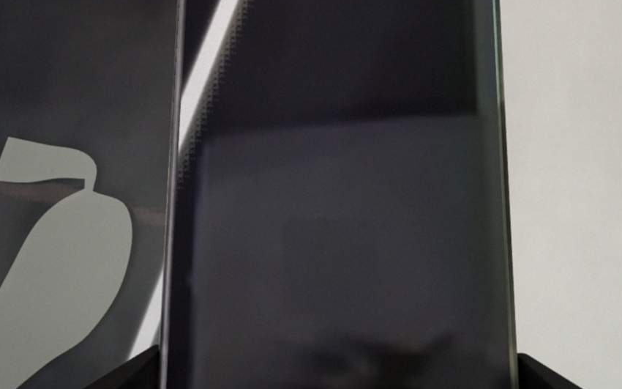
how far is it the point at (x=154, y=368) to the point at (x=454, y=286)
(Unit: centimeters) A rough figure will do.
It's about 6 centimeters.
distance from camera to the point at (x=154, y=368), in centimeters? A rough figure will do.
I'd say 10 centimeters.
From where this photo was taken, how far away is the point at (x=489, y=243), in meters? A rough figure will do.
Looks like 0.11 meters.
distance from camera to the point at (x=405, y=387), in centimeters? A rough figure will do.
About 10 centimeters from the camera.
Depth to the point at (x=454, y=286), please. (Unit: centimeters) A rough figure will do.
Depth: 11 centimeters.
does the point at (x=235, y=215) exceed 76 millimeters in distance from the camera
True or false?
True
